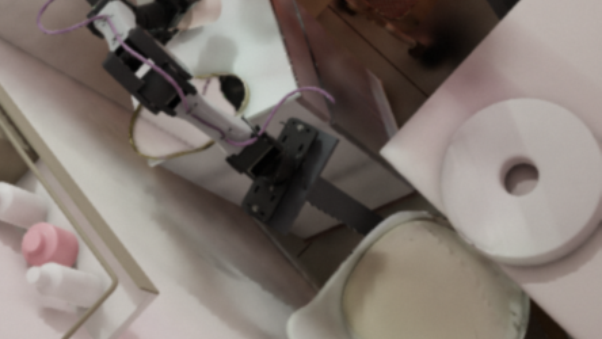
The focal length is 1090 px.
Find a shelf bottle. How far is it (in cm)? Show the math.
Location: (45, 284)
Edges: (59, 300), (69, 268)
Apparent size = √((69 - 59)² + (300 - 268)²) = 34 px
True size ≈ 4.3 cm
Depth = focal length · true size / apparent size = 1090 · 4.3 / 34 = 137.9 cm
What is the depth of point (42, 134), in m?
2.08
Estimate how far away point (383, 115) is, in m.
2.84
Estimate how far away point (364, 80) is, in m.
2.82
